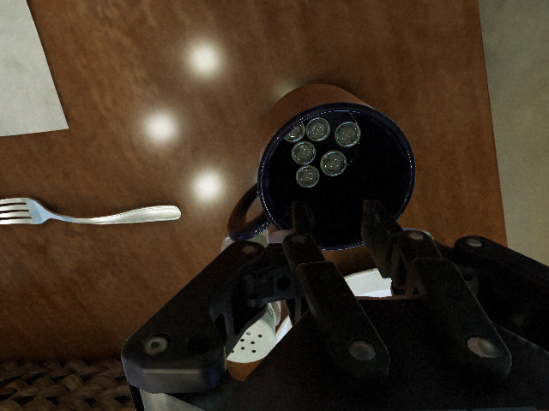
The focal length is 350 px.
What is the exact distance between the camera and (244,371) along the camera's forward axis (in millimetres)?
371

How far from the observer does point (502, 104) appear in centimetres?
103.5

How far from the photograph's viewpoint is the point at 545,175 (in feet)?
3.729

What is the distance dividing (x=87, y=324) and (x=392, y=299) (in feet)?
1.114

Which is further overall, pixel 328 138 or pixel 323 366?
pixel 328 138

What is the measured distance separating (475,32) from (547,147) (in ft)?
3.708

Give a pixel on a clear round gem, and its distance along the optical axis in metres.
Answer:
(346, 133), 0.248 metres

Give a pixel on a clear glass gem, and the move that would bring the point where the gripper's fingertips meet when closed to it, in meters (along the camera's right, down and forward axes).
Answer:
(299, 150), offset (-0.011, -0.047, 0.080)

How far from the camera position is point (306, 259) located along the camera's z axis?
11.3 cm

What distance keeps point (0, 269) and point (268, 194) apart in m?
0.286

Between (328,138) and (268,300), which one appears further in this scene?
(328,138)

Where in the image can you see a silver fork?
[154, 212]

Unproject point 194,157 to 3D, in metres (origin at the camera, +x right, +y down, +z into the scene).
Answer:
(-0.063, -0.038, 0.271)

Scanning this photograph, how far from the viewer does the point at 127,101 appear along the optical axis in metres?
0.253

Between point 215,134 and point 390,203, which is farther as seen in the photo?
point 215,134

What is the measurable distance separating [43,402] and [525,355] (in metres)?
0.379

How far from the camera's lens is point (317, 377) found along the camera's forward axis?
7.5 centimetres

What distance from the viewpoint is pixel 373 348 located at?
0.240 feet

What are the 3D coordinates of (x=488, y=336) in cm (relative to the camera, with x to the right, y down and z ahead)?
(4.7, 2.9, 7.6)

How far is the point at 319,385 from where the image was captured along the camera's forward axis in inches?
2.87
